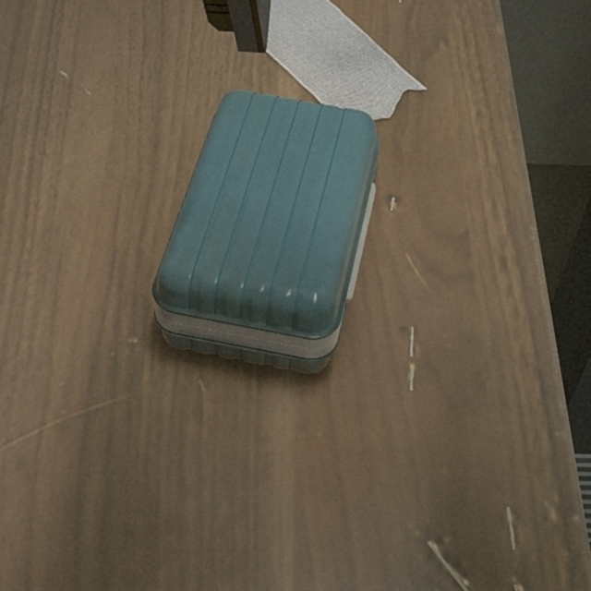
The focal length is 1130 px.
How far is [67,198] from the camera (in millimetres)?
508

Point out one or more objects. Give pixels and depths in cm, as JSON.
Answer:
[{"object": "teal case", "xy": [259, 257], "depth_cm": 42.9}]

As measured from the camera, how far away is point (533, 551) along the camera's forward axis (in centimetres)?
41.1

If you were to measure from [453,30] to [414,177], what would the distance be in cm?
11.1

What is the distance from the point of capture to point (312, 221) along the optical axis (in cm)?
44.1

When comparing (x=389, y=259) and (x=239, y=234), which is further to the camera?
(x=389, y=259)

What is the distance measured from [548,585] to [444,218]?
6.96 inches

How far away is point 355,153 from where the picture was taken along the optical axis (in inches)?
18.35

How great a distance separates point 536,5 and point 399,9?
98.7 cm

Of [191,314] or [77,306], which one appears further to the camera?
[77,306]

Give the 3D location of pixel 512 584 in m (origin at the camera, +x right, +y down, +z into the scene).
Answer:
(0.078, 0.104, 0.403)

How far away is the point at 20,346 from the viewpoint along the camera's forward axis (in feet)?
1.499

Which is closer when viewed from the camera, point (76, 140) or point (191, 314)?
point (191, 314)

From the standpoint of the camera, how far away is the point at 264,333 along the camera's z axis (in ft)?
1.413

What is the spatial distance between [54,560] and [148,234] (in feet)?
0.511

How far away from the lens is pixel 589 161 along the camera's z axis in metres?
1.750

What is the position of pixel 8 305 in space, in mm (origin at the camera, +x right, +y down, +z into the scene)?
(-120, 4, 470)

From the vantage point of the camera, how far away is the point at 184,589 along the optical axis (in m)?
0.397
